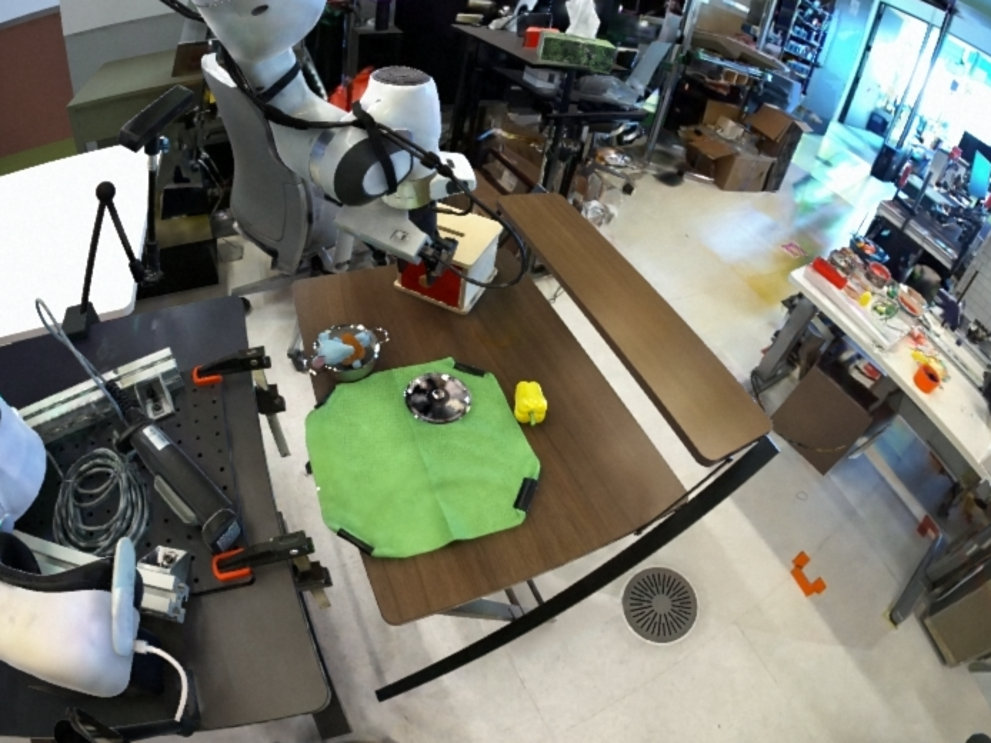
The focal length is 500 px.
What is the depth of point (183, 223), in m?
2.130
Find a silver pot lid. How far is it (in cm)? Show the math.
Position in the image: (420, 393)
Edge pixels: (404, 398), (470, 398)
Span in pixels = 470 - 404 = 66 px
True span ~ 9.7 cm
Distance from the camera = focal length * true span / span in pixels = 500 * 9.7 / 66 = 73.5 cm
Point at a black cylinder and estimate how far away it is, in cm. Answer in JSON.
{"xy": [152, 445], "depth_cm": 45.1}
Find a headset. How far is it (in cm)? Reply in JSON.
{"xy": [89, 639], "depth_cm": 22.6}
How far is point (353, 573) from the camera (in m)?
1.130
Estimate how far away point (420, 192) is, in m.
0.628
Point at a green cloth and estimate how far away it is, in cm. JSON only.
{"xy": [466, 493], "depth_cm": 61.8}
